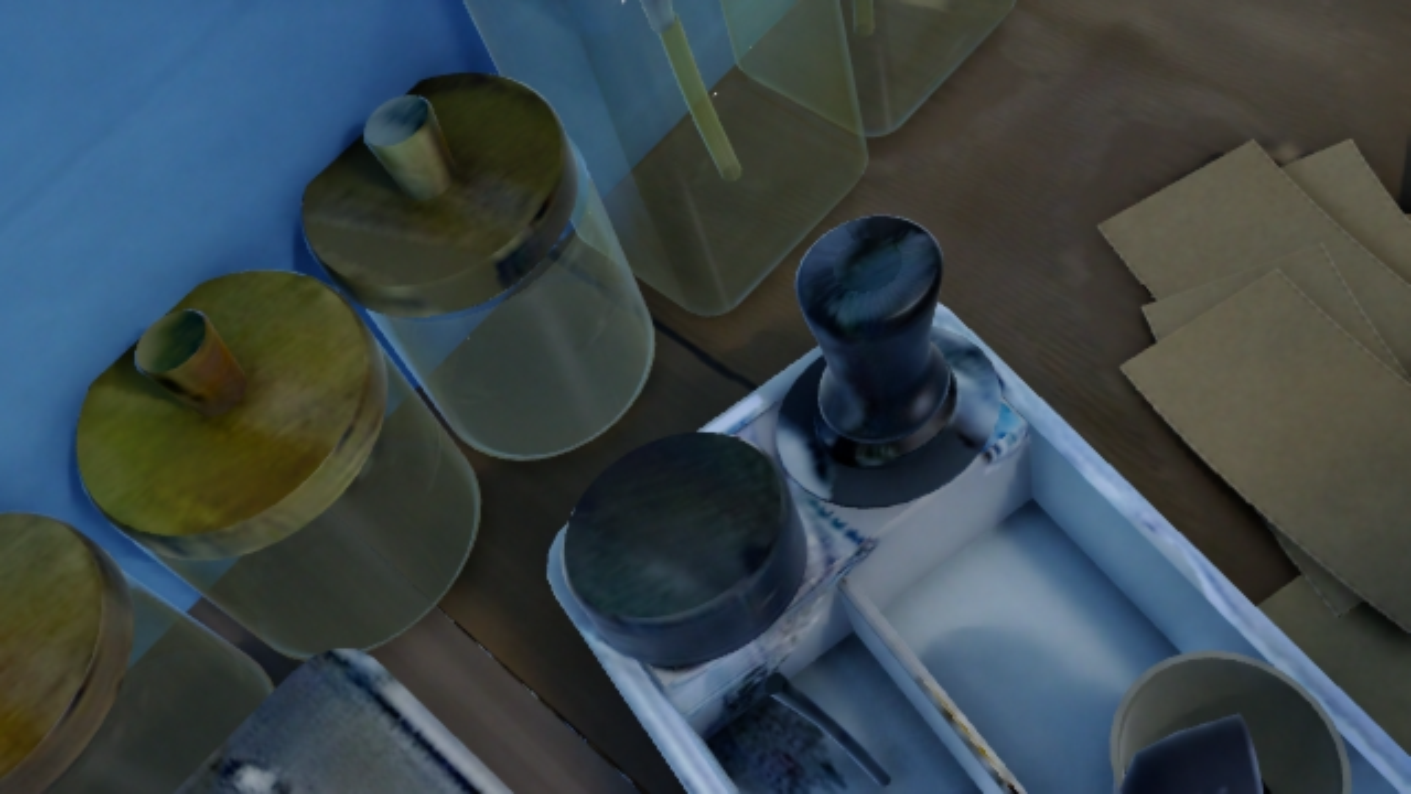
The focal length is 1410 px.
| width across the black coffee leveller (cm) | 6.4 |
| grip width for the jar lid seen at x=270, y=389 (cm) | 8.9 |
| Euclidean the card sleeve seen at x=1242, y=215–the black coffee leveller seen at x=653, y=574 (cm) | 25.1 |
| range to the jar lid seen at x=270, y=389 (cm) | 40.4 |
